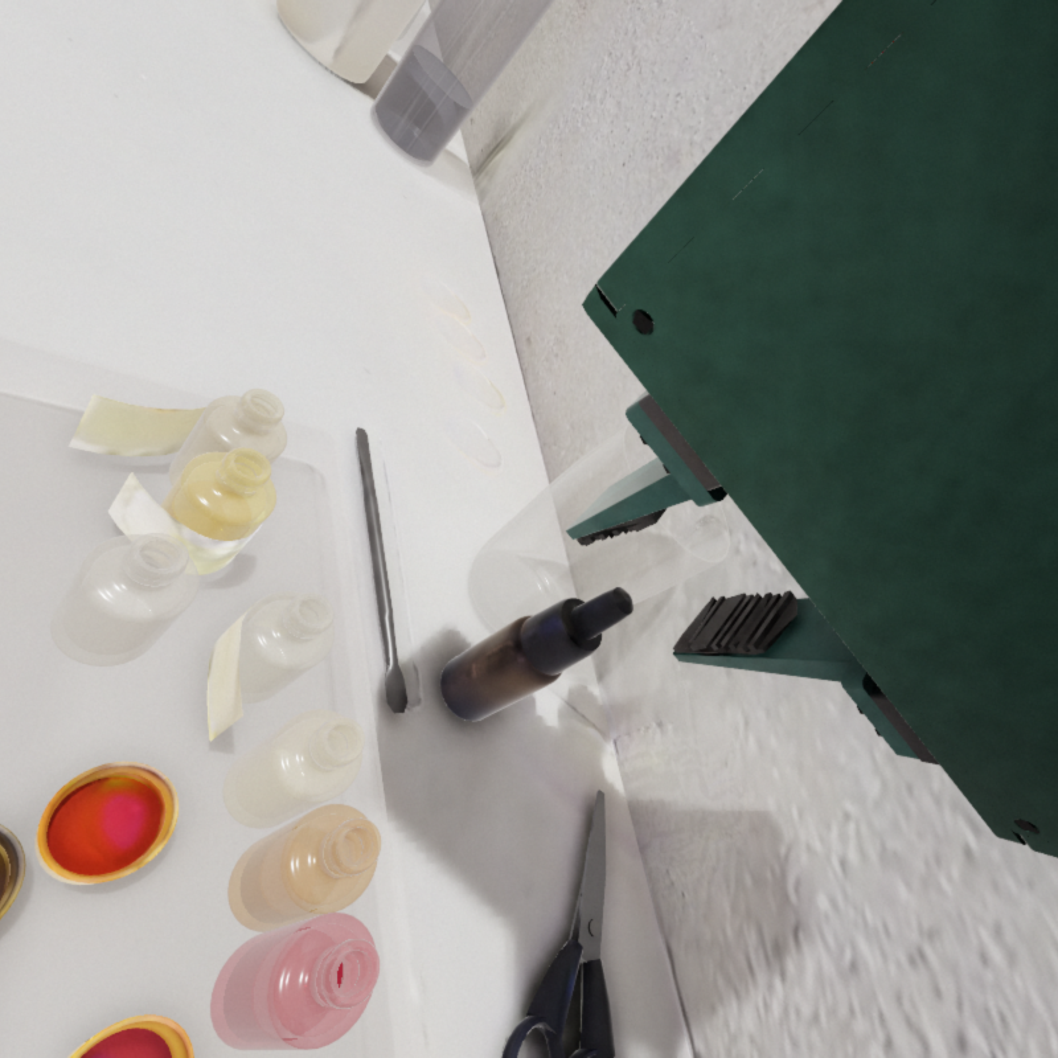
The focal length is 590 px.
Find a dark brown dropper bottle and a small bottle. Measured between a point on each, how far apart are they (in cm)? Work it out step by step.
Dark brown dropper bottle: pixel (463, 684), depth ~ 23.4 cm
Small bottle: pixel (311, 851), depth ~ 14.7 cm
Offset in the image plane ~ 2.5 cm
Depth offset = 23.4 - 14.7 = 8.7 cm
Straight-line distance = sqrt(offset in the image plane**2 + depth offset**2) = sqrt(2.5**2 + 8.7**2) = 9.1 cm
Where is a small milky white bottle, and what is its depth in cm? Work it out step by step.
Position in the image: (261, 780)
Edge pixels: (271, 733), (318, 805)
Apparent span = sqrt((318 - 271)**2 + (805 - 733)**2) = 86 px
Actual span ~ 2.3 cm
Depth = focal length * actual span / apparent span = 590 * 2.3 / 86 = 15.8 cm
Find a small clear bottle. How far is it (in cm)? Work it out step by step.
Position in the image: (101, 624)
Edge pixels: (83, 561), (162, 634)
Apparent span = sqrt((162 - 83)**2 + (634 - 561)**2) = 108 px
Actual span ~ 2.7 cm
Depth = focal length * actual span / apparent span = 590 * 2.7 / 108 = 14.8 cm
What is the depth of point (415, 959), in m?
0.189
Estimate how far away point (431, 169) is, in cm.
47.8
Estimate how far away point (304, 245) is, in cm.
31.8
